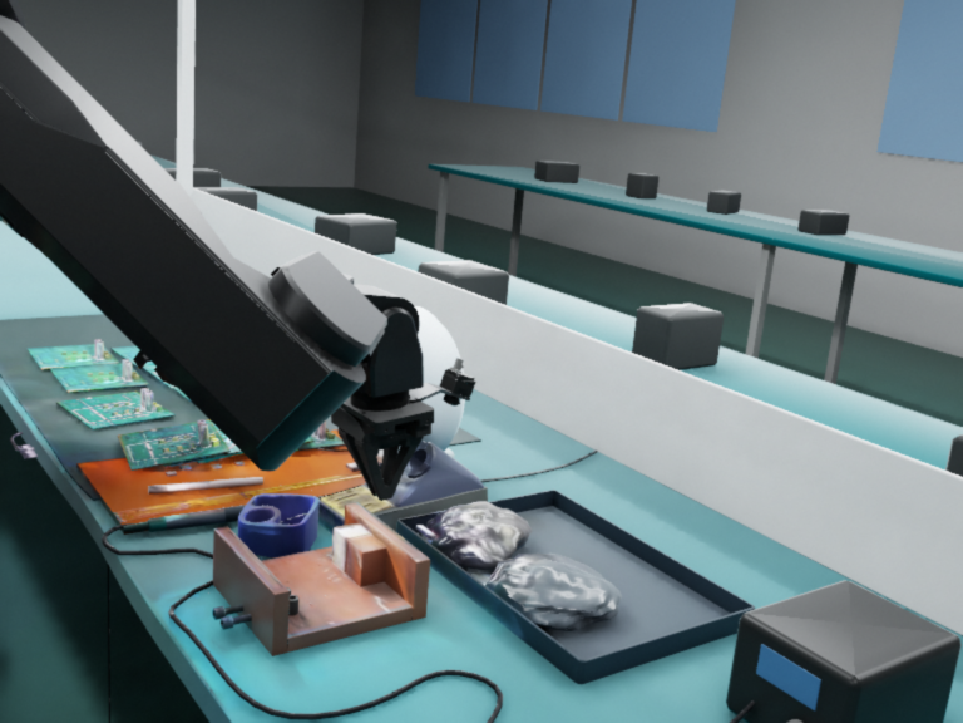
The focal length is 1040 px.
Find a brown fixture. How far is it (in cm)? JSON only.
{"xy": [321, 590], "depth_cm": 101.3}
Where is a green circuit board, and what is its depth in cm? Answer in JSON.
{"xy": [178, 449], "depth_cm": 133.1}
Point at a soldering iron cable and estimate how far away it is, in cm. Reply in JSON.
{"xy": [302, 716], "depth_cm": 83.4}
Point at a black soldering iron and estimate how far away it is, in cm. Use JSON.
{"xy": [179, 522], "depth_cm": 114.1}
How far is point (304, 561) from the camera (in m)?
1.067
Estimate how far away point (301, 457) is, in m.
1.370
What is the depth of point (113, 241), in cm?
64.2
